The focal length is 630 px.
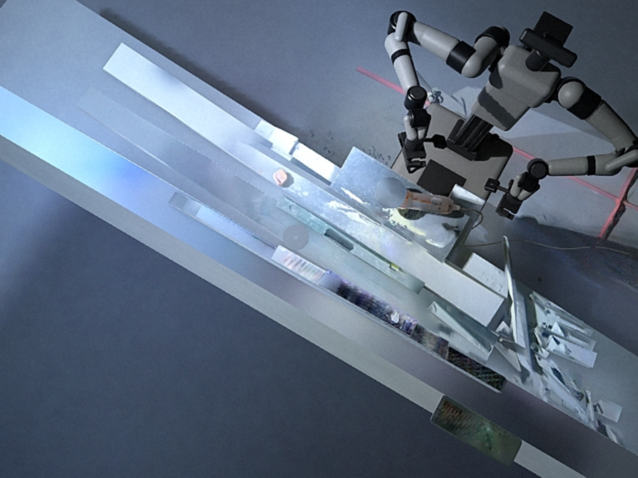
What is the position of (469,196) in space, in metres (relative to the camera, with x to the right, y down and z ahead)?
(0.578, -0.164, 2.408)

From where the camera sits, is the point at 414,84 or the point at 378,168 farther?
the point at 378,168

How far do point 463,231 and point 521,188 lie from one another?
329mm

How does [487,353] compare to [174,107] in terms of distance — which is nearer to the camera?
[487,353]

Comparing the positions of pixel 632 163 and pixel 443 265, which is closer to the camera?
pixel 632 163

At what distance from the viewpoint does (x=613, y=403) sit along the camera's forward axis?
2278mm

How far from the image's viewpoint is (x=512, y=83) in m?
2.034

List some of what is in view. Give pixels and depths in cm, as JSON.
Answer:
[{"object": "pale teal bar", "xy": [391, 270], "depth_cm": 229.3}, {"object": "pale blue-green block", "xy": [467, 333], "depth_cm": 226.0}, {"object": "long pale blue-grey strip", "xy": [233, 229], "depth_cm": 194.1}]

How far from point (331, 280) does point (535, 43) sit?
3.068 ft

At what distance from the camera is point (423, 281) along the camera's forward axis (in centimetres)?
231.3

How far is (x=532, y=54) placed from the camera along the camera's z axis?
1944 mm

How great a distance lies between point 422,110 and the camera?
6.333ft

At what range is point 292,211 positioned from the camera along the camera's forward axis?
231.9 centimetres

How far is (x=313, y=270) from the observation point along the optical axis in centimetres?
190.9

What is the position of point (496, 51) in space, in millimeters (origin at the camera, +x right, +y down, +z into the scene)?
(573, -608, 2027)

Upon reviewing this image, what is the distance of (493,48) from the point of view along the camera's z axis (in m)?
2.017

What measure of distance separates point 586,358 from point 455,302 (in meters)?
0.513

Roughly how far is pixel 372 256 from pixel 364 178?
0.310m
